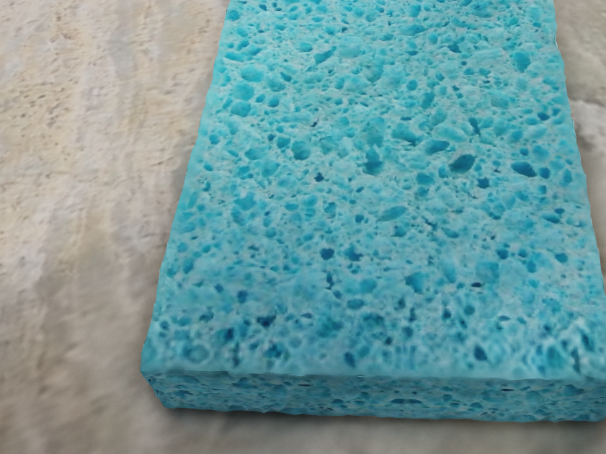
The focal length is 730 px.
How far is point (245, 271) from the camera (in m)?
0.126
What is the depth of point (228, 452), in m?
0.123
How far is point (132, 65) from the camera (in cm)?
18.1
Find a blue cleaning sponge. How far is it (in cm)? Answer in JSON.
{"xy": [307, 254], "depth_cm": 12.8}
